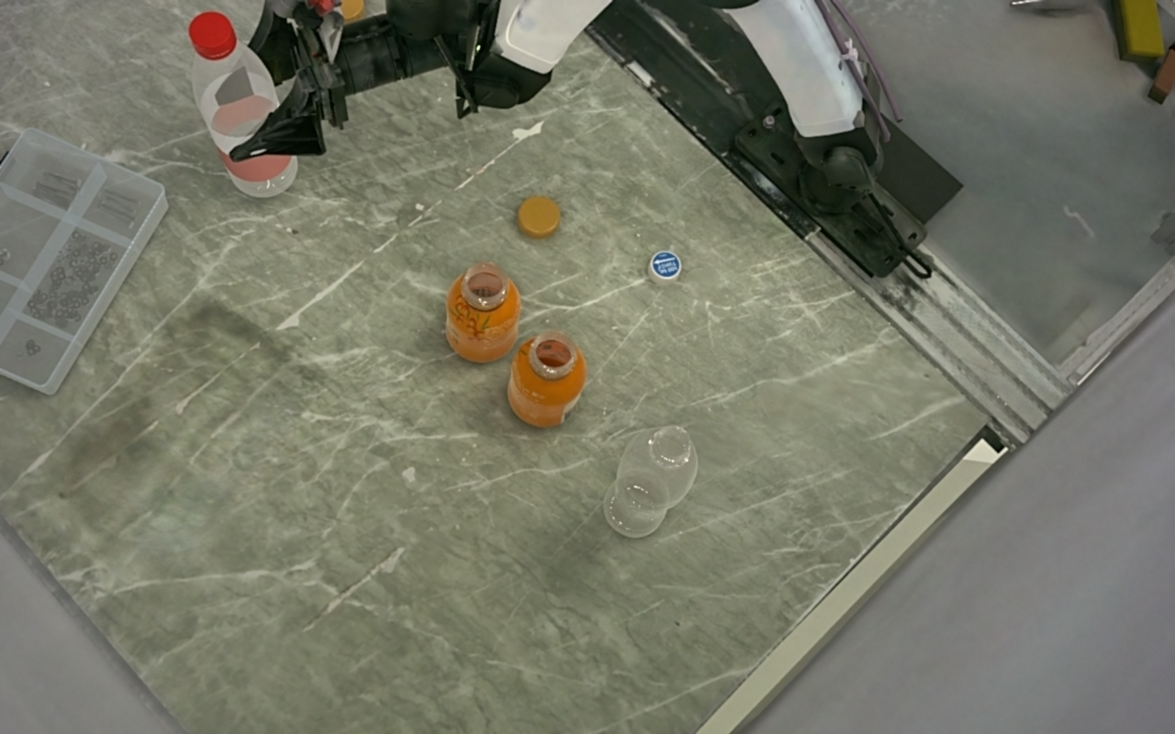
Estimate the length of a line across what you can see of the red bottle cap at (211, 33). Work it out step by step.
Actual size ≈ 3.5 cm
Edge pixels: (204, 11), (219, 54)
Size in the image = sqrt((219 - 204)^2 + (54 - 11)^2) = 46 px
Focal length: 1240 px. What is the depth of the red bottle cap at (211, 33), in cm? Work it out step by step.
Distance from the camera = focal length * actual size / size in the image = 1240 * 3.5 / 46 = 94.3 cm
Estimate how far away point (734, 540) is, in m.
1.09
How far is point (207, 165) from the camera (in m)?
1.16
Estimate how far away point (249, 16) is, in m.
1.22
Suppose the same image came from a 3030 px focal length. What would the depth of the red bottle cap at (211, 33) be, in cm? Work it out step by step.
Distance from the camera = focal length * actual size / size in the image = 3030 * 3.5 / 46 = 230.5 cm
